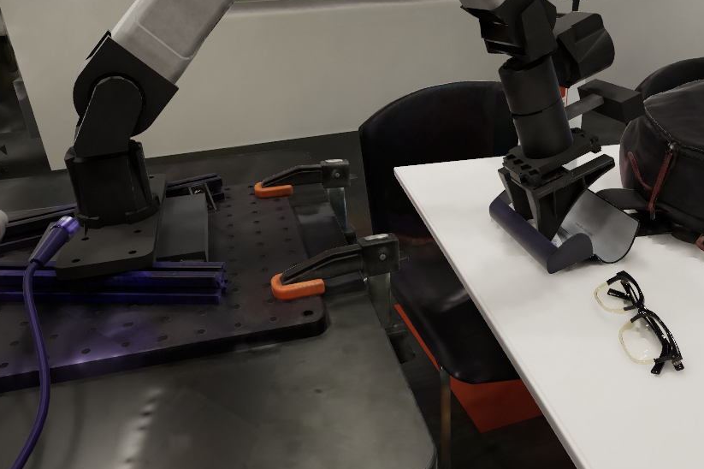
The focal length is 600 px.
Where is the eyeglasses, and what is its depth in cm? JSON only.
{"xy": [644, 349], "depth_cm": 52.3}
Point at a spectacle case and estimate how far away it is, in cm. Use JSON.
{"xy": [613, 237], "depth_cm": 71.0}
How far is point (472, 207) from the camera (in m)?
0.853
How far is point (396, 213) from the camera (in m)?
1.236
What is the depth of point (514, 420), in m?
1.471
